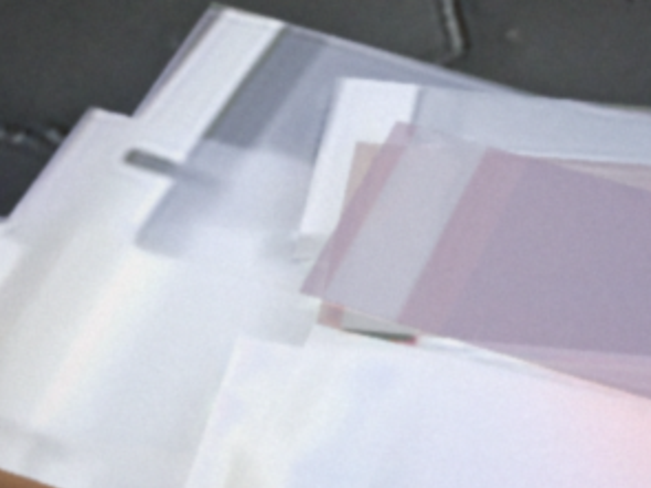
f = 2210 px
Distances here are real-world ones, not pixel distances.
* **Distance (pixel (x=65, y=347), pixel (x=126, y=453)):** 1.1 inches
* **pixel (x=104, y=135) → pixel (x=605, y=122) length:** 3.9 inches
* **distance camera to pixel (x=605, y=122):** 16.9 inches
